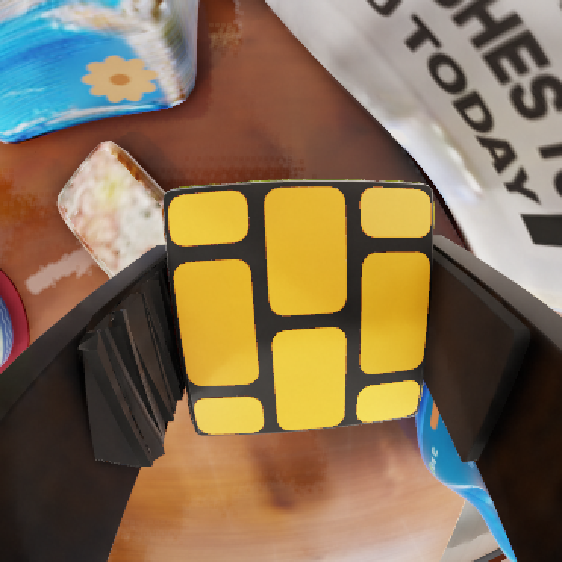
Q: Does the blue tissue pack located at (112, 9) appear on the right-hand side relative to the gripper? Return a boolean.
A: false
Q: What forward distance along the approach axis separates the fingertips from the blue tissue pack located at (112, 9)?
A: About 3.9 centimetres along the axis.
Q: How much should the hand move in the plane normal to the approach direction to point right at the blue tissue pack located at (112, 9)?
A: You'd move 7.1 centimetres to the left and 10.2 centimetres up.
